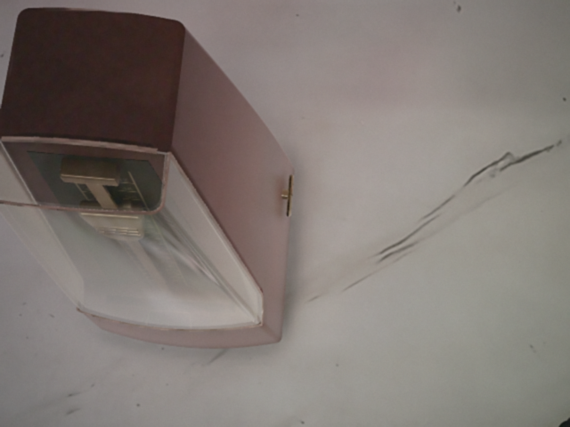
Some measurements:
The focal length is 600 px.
Q: Depth estimate for the surface at [105, 146], please.
A: The surface at [105, 146] sits about 119 mm away.
Q: how far away is the surface at [269, 296] from the camera in this shot
A: Roughly 257 mm.
Q: How much further from the lens than the brown metronome @ [128, 98] is the surface at [394, 418]?
A: 179 mm, approximately.
Q: How far from the camera would you say the surface at [346, 103] is?
A: 336 mm or so.
Q: Work out how far the surface at [317, 279] is from the brown metronome @ [128, 98].
A: Around 207 mm.
Q: Tell me the distance between the camera and the surface at [208, 390].
A: 303 mm.
Q: Depth reading at the surface at [139, 372]?
A: Its depth is about 304 mm.
